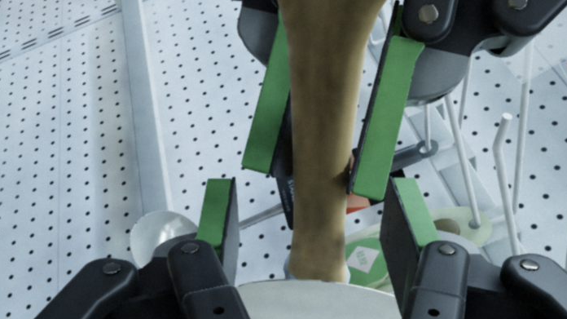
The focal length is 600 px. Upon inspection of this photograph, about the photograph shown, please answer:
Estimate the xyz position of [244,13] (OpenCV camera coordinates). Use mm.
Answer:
(-10, -36, 148)

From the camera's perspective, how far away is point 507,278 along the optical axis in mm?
142

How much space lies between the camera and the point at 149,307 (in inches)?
5.67

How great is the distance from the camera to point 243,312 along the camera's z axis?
0.122 m

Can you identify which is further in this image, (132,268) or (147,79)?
(147,79)

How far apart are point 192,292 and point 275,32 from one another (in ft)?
0.212

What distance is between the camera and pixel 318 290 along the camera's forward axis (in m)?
0.208

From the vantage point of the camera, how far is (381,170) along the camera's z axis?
0.139m

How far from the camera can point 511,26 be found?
134 mm

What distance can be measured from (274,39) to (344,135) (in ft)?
0.114

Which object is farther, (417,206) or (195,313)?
(417,206)

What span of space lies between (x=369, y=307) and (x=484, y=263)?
7.3 centimetres

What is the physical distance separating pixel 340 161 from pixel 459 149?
1.035ft

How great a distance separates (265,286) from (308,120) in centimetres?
10.2

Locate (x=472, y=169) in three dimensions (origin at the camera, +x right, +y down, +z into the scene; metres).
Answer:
(0.176, 0.009, 0.558)

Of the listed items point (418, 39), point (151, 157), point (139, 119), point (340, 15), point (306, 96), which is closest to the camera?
point (340, 15)

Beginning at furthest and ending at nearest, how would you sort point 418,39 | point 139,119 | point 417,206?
point 139,119 > point 417,206 > point 418,39

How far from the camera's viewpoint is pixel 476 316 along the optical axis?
14.6 cm

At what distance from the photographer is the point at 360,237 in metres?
0.541

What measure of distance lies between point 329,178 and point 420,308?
0.038 metres

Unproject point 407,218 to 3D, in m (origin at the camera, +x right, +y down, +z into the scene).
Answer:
(0.034, 0.016, 0.166)

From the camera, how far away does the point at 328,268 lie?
20.0cm

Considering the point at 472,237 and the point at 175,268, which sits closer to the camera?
the point at 175,268
